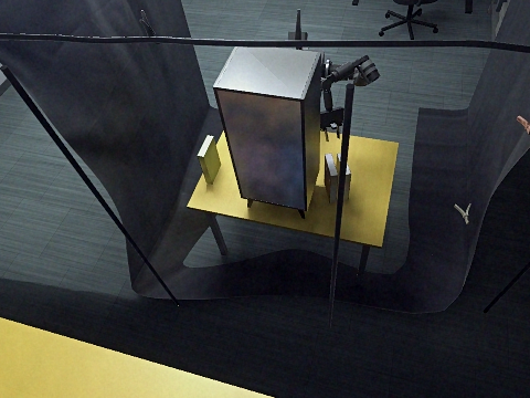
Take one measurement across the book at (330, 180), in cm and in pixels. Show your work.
Real size ≈ 29.9 cm
Opposite edges: (330, 153), (330, 202)
Apparent size = 202 − 153 = 49 px
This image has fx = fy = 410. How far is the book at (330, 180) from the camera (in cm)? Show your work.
Depth = focal length × real size ÷ apparent size = 410 × 29.9 ÷ 49 = 250.2 cm
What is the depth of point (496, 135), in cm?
266.3
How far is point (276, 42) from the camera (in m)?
1.275
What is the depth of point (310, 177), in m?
2.234
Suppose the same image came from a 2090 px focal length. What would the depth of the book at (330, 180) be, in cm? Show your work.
Depth = focal length × real size ÷ apparent size = 2090 × 29.9 ÷ 49 = 1275.3 cm
